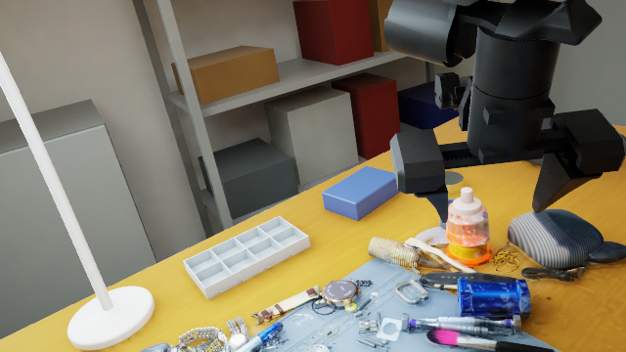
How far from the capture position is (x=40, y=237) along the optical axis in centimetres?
119.2

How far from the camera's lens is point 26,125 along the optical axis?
50.0 cm

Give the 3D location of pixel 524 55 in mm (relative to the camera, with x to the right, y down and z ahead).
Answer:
(145, -82, 305)

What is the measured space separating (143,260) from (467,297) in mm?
1108

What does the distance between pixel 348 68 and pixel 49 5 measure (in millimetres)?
1000

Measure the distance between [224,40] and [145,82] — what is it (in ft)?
1.129

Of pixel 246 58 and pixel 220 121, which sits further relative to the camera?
pixel 220 121

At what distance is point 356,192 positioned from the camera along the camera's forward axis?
747mm

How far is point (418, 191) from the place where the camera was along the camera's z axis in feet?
1.270

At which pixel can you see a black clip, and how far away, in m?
(547, 271), 0.544 m

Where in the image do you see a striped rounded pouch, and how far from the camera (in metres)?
(527,231), 0.575 metres

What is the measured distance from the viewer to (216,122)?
6.012 ft

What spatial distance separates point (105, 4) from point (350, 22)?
84.0cm

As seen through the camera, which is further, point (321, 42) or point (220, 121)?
point (220, 121)

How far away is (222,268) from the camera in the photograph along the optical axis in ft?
2.164

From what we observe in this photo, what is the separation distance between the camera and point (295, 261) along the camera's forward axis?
658mm

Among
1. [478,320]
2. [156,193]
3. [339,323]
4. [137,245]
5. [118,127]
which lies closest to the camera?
[478,320]

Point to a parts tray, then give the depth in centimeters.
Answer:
[262, 251], 69.0 centimeters

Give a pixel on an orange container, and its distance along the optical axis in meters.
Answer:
(462, 213), 0.560 meters

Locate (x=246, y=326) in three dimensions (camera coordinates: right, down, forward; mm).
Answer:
(-82, 185, 552)

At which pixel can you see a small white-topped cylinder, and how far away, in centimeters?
(242, 339), 50.8 centimeters

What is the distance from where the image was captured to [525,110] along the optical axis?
335 millimetres
